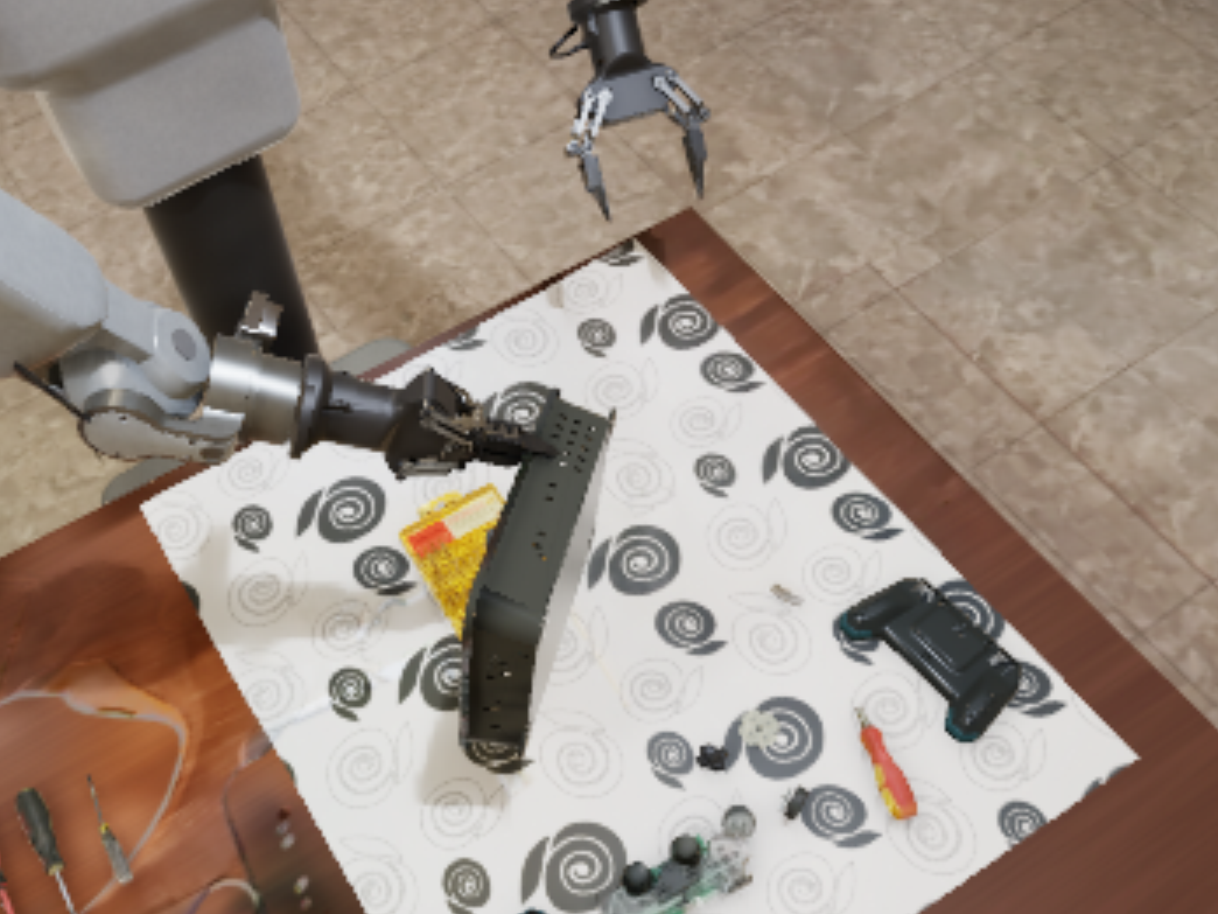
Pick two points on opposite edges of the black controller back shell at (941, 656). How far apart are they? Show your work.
True size ≈ 14.4 cm
Opposite edges: (875, 592), (1000, 713)
Size in pixels = √((1000 - 875)² + (713 - 592)²) = 174 px
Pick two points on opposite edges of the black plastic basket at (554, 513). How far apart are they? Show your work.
True size ≈ 27.5 cm
Opposite edges: (475, 742), (583, 406)
Size in pixels = √((583 - 475)² + (742 - 406)²) = 353 px
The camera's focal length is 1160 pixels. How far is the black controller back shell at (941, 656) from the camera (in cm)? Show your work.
Depth = focal length × true size / size in pixels = 1160 × 14.4 / 174 = 96.0 cm
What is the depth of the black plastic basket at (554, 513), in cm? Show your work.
Depth = focal length × true size / size in pixels = 1160 × 27.5 / 353 = 90.4 cm
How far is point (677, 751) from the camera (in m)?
1.00
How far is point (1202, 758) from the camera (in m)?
0.96
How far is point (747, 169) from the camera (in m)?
2.42
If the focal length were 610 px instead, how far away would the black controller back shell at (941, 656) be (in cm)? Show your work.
Depth = focal length × true size / size in pixels = 610 × 14.4 / 174 = 50.5 cm
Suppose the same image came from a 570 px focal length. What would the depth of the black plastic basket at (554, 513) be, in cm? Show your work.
Depth = focal length × true size / size in pixels = 570 × 27.5 / 353 = 44.4 cm
